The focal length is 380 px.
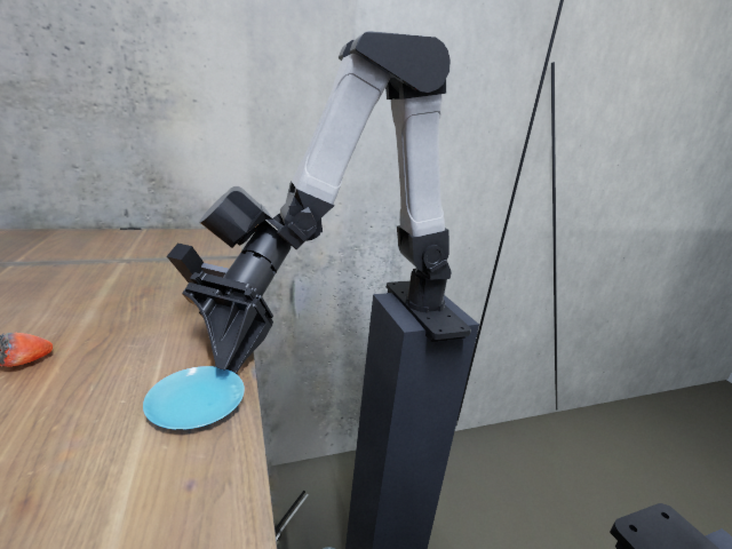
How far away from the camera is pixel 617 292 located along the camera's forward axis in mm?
1582

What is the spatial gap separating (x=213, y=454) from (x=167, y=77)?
836 millimetres

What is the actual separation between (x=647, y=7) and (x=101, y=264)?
1.615 m

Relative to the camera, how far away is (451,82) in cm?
104.7

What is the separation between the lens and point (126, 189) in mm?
902

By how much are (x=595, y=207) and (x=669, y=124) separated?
374mm

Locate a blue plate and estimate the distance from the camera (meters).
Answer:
[200,394], 0.422 meters

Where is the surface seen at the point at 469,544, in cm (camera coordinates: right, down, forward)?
(31.6, 82.7, 116.7)

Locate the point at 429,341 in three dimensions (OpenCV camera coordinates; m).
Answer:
(0.103, 0.109, 0.621)

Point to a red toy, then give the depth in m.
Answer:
[12, 347], 0.420 m

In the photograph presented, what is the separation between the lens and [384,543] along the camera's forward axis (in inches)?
31.40

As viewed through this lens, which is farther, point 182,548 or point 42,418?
point 42,418

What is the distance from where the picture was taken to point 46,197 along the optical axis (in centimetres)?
86.0

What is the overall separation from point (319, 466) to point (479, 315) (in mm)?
797

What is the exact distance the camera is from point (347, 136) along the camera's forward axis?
505mm

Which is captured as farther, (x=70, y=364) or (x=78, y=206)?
(x=78, y=206)

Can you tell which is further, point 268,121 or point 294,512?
point 294,512

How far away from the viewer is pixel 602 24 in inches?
44.13

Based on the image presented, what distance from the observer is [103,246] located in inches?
31.86
